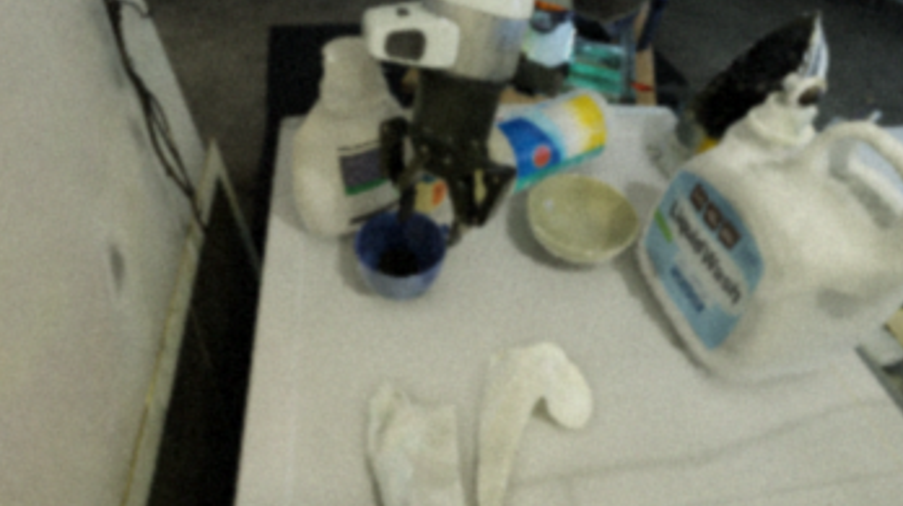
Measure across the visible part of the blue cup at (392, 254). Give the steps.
Actual size ≈ 10.7 cm
Opposite edges: (355, 251), (443, 260)
Size in the image = √((443 - 355)² + (260 - 251)²) = 88 px
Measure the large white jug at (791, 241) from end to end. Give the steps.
Actual size ≈ 23.6 cm
Opposite edges: (711, 148), (872, 334)
Size in the image = √((872 - 711)² + (334 - 148)²) = 246 px
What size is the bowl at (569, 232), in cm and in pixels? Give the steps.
Actual size ≈ 13.7 cm
Opposite edges: (529, 217), (637, 217)
Size in the image = 637 - 529 = 108 px
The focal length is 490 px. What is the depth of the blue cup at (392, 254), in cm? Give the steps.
Depth = focal length · actual size / size in the image = 490 · 10.7 / 88 = 59.6 cm
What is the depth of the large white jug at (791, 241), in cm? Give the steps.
Depth = focal length · actual size / size in the image = 490 · 23.6 / 246 = 47.0 cm
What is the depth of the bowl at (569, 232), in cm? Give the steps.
Depth = focal length · actual size / size in the image = 490 · 13.7 / 108 = 62.2 cm
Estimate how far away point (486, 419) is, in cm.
47.5
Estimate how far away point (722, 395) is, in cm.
52.4
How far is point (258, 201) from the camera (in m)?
2.090
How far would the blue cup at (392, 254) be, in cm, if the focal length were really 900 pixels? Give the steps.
Depth = focal length · actual size / size in the image = 900 · 10.7 / 88 = 109.4 cm
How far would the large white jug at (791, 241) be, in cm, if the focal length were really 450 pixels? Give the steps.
Depth = focal length · actual size / size in the image = 450 · 23.6 / 246 = 43.2 cm
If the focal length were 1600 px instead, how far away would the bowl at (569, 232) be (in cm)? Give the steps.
Depth = focal length · actual size / size in the image = 1600 · 13.7 / 108 = 203.0 cm
